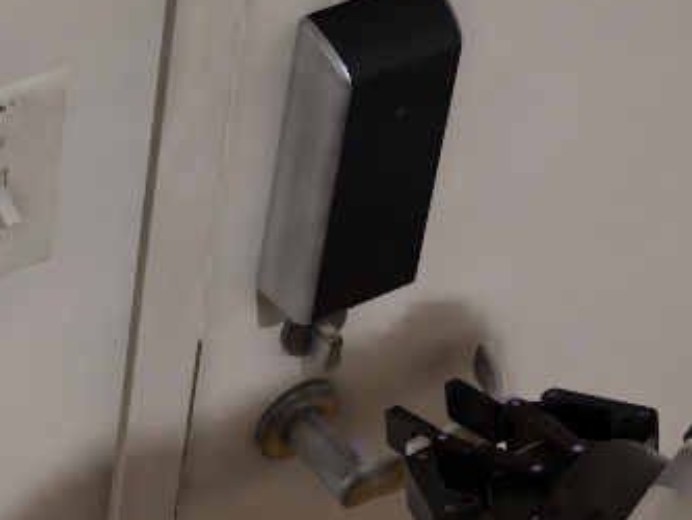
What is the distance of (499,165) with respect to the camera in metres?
1.623

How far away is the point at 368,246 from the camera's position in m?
1.533

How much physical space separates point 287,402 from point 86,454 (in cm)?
12.4

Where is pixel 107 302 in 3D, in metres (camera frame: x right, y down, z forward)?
(-0.112, 0.020, 1.498)

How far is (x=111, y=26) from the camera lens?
1.368 m

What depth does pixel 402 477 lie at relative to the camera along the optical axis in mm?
1648

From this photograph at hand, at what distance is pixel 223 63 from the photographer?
4.647 ft

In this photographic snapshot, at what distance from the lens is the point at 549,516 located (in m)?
1.427

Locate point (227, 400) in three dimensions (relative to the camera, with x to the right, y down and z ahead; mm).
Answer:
(-60, 71, 1618)

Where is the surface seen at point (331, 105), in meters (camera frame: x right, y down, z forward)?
(-0.007, -0.071, 1.454)

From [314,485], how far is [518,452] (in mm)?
256

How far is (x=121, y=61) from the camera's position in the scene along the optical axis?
138.8 centimetres

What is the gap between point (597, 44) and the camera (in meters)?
1.602

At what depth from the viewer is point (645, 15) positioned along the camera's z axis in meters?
1.610
